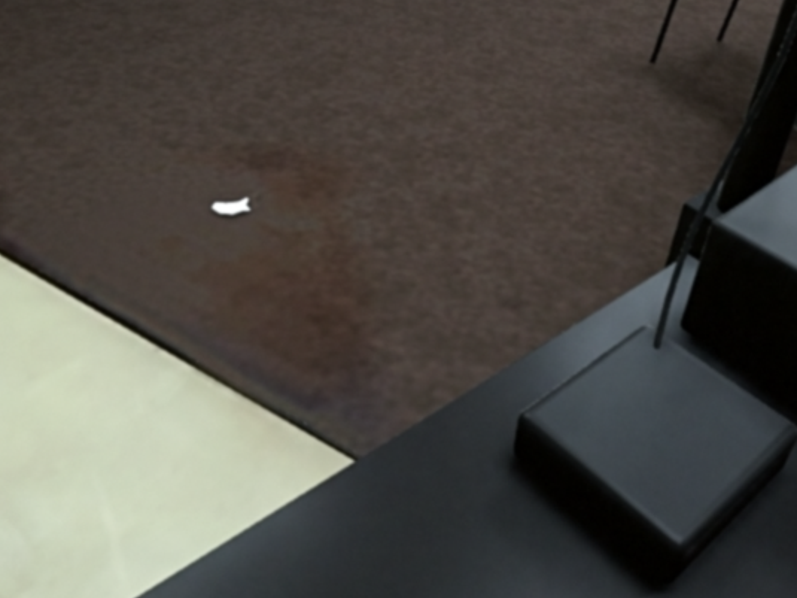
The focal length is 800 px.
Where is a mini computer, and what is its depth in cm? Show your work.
Position in the image: (598, 442)
Endpoints: (576, 371), (738, 514)
Apparent span = √((738 − 576)² + (514 − 371)²) = 216 px
Physical span ≈ 11.4 cm
Depth = focal length × physical span / apparent span = 800 × 11.4 / 216 = 42.2 cm
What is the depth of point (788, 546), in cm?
42.6
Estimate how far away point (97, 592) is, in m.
1.241
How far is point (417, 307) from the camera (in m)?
1.773
